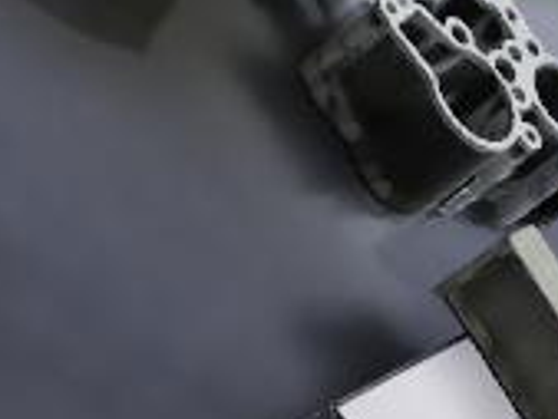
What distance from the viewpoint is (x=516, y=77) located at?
0.94 m

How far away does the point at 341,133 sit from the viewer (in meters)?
0.94

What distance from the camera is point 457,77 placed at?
941 millimetres

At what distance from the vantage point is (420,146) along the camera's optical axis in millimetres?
917

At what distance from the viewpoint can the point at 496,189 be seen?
0.96m

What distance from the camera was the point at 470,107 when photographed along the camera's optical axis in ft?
3.10

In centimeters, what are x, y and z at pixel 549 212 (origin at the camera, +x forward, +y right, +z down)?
(97.6, 8.1, 0.1)

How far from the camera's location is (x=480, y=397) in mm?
882

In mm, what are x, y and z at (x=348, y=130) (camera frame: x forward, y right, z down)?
(934, 20, -23)

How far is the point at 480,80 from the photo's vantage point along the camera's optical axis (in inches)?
36.97

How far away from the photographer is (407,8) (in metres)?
0.92

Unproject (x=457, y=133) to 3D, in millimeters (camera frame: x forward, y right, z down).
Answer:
(910, 50, -21)
